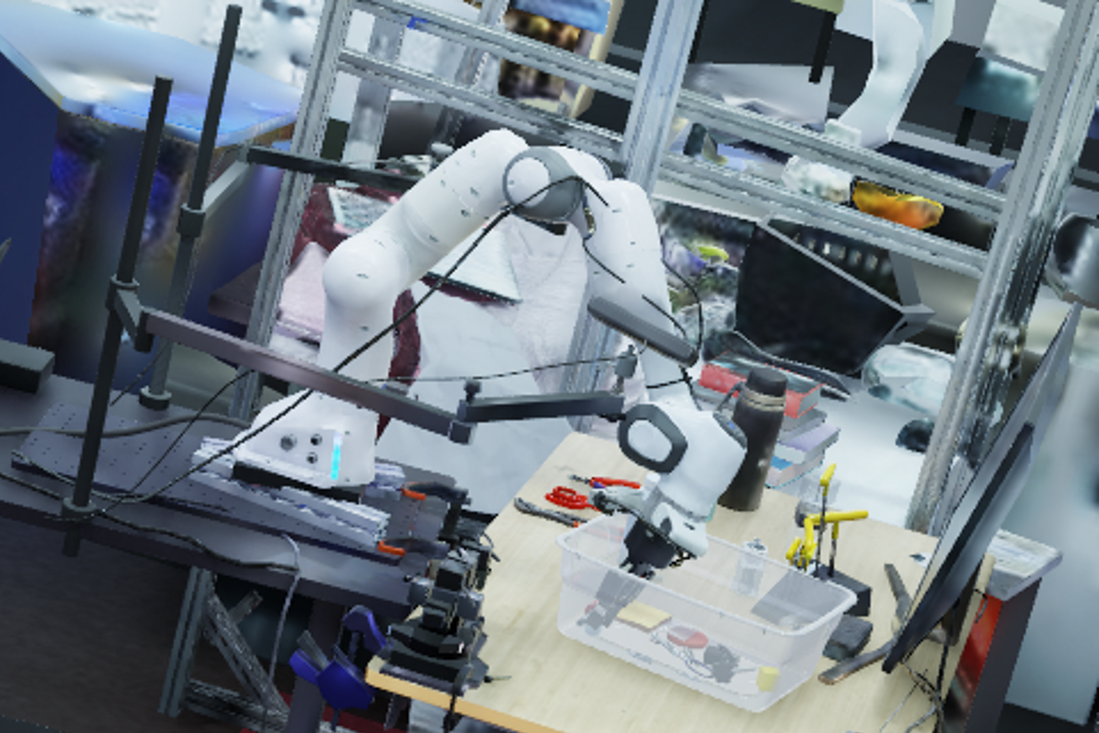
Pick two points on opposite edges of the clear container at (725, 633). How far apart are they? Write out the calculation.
Actual span ≈ 40.4 cm
Opposite edges: (562, 555), (820, 658)
Span in pixels = √((820 − 562)² + (658 − 555)²) = 278 px
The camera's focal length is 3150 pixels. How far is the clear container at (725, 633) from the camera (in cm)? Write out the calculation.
Depth = focal length × actual span / span in pixels = 3150 × 40.4 / 278 = 457.8 cm
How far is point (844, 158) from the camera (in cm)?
546.6
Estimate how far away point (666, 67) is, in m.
5.27
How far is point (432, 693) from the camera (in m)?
4.32
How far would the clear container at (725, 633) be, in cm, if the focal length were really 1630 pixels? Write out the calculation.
Depth = focal length × actual span / span in pixels = 1630 × 40.4 / 278 = 236.9 cm
